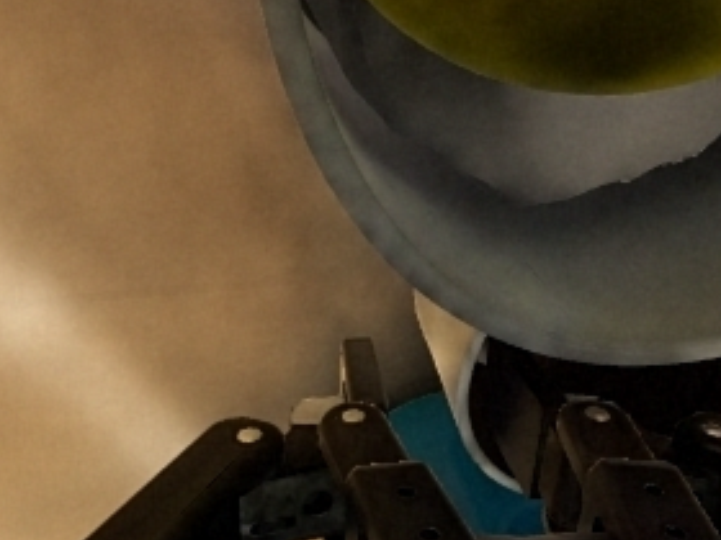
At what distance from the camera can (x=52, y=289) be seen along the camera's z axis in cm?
18.2

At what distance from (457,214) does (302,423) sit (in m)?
0.054

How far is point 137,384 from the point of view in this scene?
200 millimetres

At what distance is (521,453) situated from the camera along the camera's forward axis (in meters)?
0.141

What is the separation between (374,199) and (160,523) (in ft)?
0.181

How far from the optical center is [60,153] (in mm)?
168

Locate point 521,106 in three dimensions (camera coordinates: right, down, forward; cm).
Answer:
(1.9, -1.9, 8.9)

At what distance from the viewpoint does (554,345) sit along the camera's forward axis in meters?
0.074

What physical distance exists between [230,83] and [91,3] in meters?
0.034

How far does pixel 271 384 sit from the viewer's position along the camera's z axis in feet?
0.690

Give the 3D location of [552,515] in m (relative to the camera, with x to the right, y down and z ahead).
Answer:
(0.036, 0.047, 0.128)

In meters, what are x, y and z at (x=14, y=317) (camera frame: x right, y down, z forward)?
(-0.095, 0.014, 0.183)

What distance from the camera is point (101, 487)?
21.4 cm

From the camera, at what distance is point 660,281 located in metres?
0.089

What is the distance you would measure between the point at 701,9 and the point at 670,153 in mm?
53

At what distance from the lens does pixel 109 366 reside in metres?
0.196
